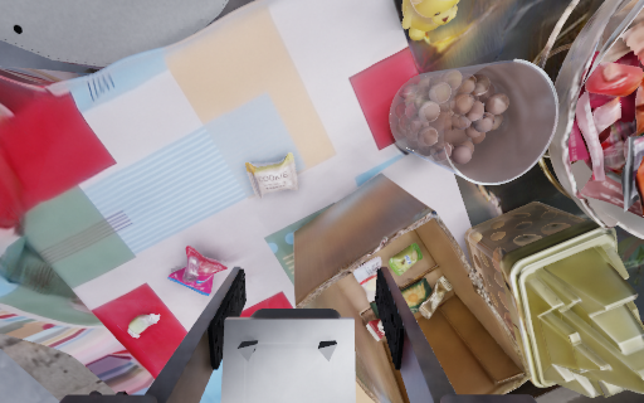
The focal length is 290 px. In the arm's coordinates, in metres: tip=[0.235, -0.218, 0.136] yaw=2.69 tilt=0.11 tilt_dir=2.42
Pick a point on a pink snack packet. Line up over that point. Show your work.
Pink snack packet: at (194, 275)
Going straight down, the gripper lands at: (299, 189)
Gap right in the image ≈ -0.139 m
Gap up in the image ≈ -0.102 m
Image right, in the arm's axes = (cos(yaw), sin(yaw)) = (cos(2.69), sin(2.69)) = (-0.900, 0.436)
Image up, in the arm's axes = (-sin(yaw), cos(yaw)) = (-0.436, -0.900)
Move = gap right · image right + gap up · image up = -0.139 · (-0.900, 0.436) + (-0.102) · (-0.436, -0.900) = (0.170, 0.031) m
Goal = tip + move = (0.235, -0.218) + (0.170, 0.031) = (0.405, -0.187) m
Distance to move = √(0.170² + 0.031²) = 0.173 m
Lined up before moving (within 0.02 m)? 0.173 ≥ 0.02, so no
